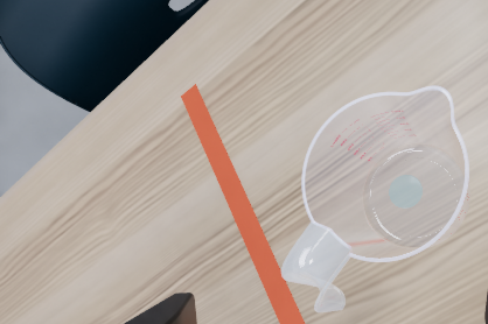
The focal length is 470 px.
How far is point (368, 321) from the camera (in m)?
0.336
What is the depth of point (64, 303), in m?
0.484
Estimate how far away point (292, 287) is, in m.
0.367
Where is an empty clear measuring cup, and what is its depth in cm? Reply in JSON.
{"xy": [383, 164], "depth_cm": 34.0}
